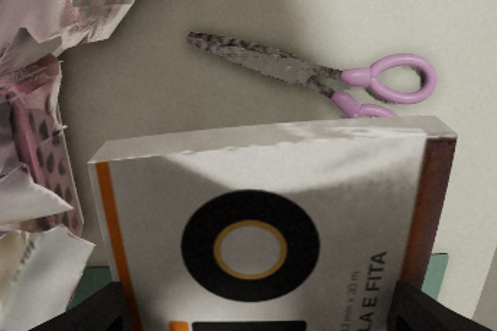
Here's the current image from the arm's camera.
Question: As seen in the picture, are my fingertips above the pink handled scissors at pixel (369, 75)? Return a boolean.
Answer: False.

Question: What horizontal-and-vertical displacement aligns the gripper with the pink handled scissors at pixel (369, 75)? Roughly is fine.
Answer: Just 0.06 m right and 0.05 m up.

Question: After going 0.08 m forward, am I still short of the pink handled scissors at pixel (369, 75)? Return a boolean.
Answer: True

